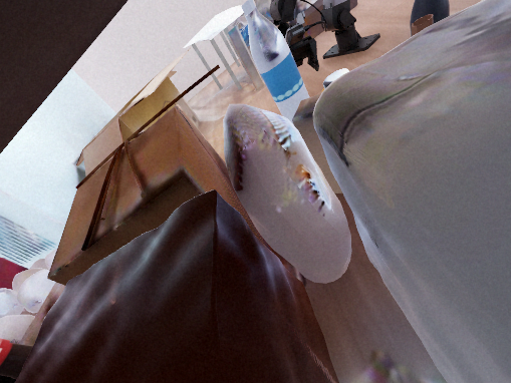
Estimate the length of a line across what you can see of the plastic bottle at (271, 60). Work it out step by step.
Real span ≈ 9.0 cm
Endpoints: (257, 67), (291, 53)
Apparent span = √((291 − 257)² + (67 − 53)²) = 37 px
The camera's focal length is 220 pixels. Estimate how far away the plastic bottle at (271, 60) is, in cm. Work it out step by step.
Distance from the camera = focal length × real span / apparent span = 220 × 9.0 / 37 = 53.5 cm
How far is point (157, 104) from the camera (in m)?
1.128
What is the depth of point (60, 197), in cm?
100.9
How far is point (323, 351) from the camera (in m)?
0.299
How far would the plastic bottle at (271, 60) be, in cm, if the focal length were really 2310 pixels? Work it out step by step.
Distance from the camera = focal length × real span / apparent span = 2310 × 9.0 / 37 = 561.9 cm
